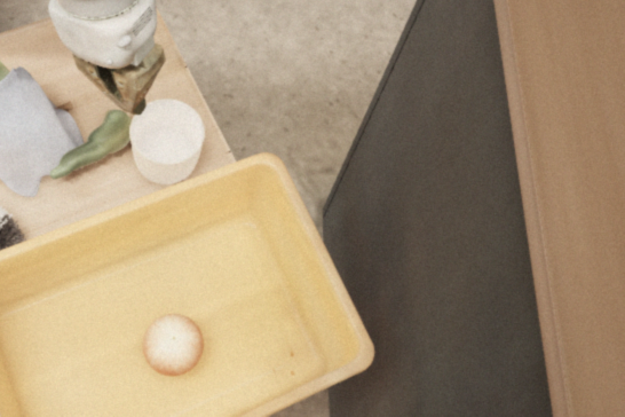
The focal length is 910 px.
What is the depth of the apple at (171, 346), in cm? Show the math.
Real span: about 7.1 cm
Opposite edges: (151, 367), (195, 323)
Span in the image = sqrt((195 - 151)^2 + (367 - 323)^2) = 62 px
Depth = focal length * real span / span in the image = 910 * 7.1 / 62 = 104.2 cm
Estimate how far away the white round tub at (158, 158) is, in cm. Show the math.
Real span: about 11.3 cm
Opposite edges: (167, 98), (167, 184)
Span in the image = 184 - 98 = 86 px
Depth = focal length * real span / span in the image = 910 * 11.3 / 86 = 119.6 cm
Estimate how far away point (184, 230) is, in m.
1.156
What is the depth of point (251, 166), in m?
1.097
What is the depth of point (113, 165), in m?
1.219
